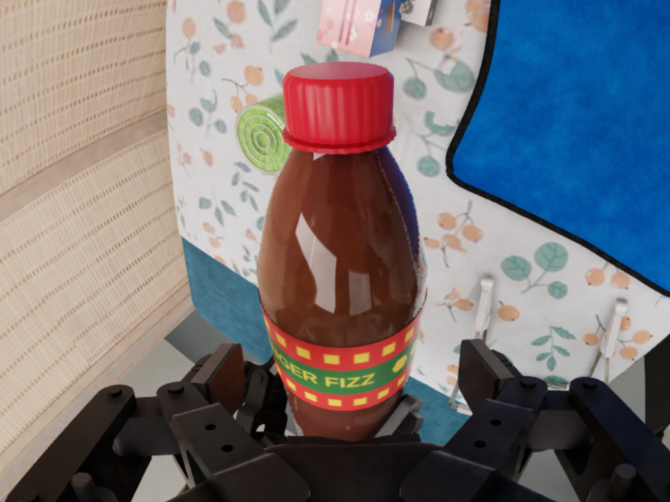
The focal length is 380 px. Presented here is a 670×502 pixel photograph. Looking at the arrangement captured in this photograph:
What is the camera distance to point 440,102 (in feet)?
1.001

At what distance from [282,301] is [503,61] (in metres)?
0.259

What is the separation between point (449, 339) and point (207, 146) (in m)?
0.421

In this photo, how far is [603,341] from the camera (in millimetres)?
322

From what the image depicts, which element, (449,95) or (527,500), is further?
(449,95)

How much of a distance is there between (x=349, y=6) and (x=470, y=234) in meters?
0.244

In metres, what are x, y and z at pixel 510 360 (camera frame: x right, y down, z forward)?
(0.220, 0.139, 0.428)

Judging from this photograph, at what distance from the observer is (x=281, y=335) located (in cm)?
12.7

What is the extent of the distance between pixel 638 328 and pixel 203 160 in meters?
0.600

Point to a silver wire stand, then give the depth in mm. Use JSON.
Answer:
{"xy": [608, 346], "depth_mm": 307}

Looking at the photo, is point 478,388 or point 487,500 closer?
point 487,500

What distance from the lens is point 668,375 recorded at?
1.267 feet

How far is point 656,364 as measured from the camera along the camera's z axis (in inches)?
16.90

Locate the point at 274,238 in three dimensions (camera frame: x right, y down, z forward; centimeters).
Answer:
(-1.8, -0.4, 11.3)

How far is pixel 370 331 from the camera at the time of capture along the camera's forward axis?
0.116 meters

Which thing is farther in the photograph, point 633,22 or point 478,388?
point 633,22

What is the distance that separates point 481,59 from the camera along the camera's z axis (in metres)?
0.264

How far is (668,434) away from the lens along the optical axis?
1.070ft

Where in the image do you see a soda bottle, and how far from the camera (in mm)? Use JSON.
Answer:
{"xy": [367, 274], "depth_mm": 107}
